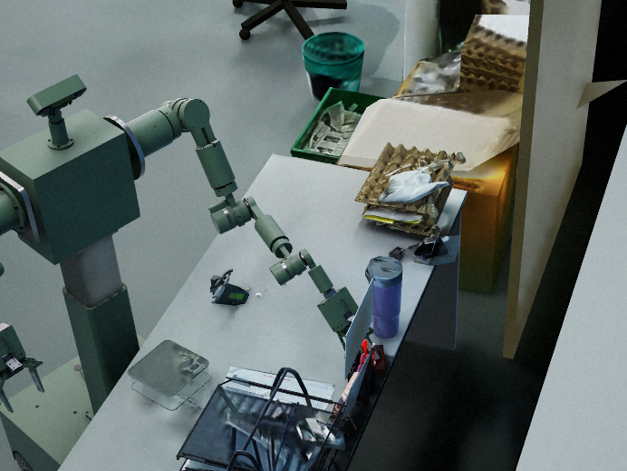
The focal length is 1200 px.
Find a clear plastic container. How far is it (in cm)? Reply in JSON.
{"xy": [168, 382], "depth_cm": 333.3}
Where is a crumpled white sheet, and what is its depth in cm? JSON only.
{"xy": [406, 186], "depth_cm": 377.9}
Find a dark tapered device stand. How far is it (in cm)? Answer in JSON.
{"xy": [224, 290], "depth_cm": 372.4}
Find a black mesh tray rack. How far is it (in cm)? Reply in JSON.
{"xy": [251, 438], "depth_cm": 291.6}
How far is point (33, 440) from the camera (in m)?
3.844
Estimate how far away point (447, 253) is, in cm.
378.3
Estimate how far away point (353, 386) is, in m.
3.125
